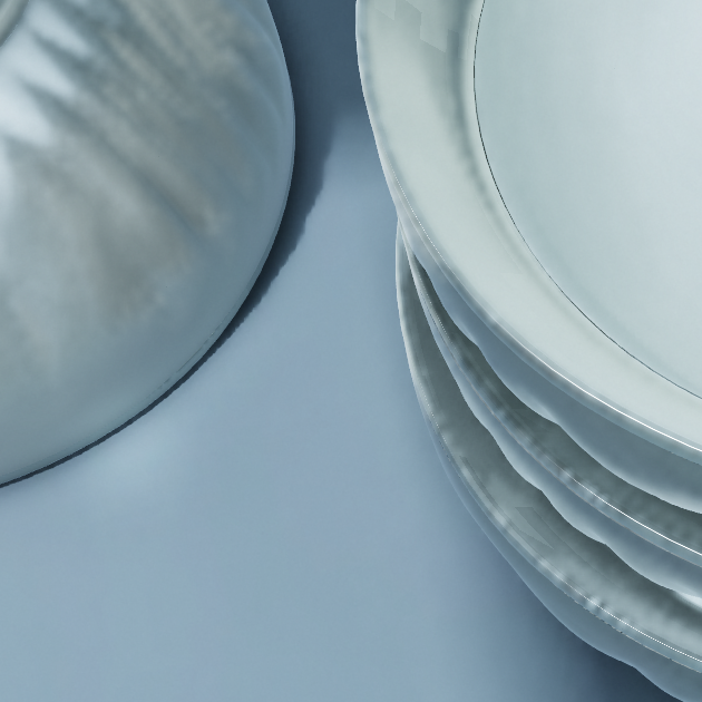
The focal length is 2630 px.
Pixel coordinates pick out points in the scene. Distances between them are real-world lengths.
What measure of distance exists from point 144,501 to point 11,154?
2.01 inches

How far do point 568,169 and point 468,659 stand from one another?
0.264 feet

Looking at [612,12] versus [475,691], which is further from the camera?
[475,691]

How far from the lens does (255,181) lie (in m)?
0.361

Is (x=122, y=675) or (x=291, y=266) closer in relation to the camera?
(x=122, y=675)

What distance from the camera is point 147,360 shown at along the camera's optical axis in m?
0.353

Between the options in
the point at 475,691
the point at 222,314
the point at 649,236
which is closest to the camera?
the point at 649,236

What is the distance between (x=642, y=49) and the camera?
29.6 centimetres

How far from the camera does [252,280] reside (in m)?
0.367

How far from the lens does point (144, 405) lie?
1.176 feet

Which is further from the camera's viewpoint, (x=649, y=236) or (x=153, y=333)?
(x=153, y=333)

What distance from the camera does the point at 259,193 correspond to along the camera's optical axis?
1.188 feet

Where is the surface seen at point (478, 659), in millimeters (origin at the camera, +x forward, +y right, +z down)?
(337, 16, 40)

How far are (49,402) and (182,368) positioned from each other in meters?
0.022

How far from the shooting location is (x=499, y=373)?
0.258 meters

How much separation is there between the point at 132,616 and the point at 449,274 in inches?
4.29

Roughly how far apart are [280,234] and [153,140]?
0.111 ft

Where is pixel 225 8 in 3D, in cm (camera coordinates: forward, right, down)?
(36.3, -1.7, -4.7)

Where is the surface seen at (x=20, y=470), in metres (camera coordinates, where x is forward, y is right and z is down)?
(0.354, -0.044, 0.016)

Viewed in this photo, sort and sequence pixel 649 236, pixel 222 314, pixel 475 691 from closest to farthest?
pixel 649 236, pixel 475 691, pixel 222 314

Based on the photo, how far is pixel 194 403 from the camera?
1.182ft

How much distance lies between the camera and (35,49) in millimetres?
339

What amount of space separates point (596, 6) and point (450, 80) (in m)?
0.029
